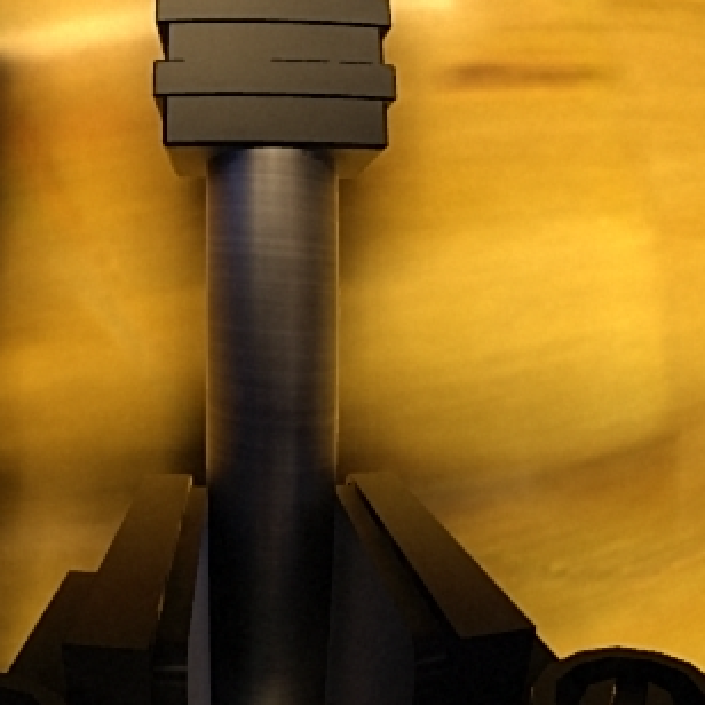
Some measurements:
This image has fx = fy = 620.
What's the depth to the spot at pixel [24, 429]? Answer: 0.077 meters.
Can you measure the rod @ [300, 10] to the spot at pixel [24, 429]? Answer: Straight line: 0.064 meters.
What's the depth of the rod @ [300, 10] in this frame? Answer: Close to 0.056 meters.
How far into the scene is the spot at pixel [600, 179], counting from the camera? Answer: I'd say 0.091 meters.
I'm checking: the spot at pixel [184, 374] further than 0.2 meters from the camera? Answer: No.
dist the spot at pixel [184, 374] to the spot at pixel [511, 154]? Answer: It's about 0.057 meters.
